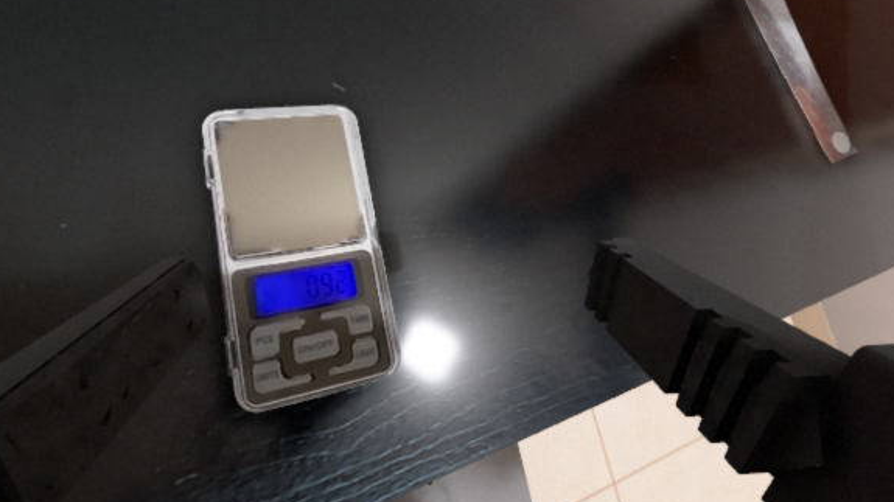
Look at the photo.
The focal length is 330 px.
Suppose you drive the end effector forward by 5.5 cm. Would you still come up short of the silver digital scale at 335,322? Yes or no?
No

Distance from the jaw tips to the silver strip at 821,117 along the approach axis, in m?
0.194 m

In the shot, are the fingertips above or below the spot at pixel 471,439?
Above

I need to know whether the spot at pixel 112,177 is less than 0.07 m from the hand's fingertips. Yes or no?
No

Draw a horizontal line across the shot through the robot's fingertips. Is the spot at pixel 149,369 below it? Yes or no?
Yes

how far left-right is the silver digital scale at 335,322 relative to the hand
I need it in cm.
2.5 cm to the left

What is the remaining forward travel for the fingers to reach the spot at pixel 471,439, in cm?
3.8 cm

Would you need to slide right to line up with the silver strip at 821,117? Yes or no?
Yes

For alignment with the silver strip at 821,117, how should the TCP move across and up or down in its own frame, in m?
0.323 m to the right, 0.024 m up

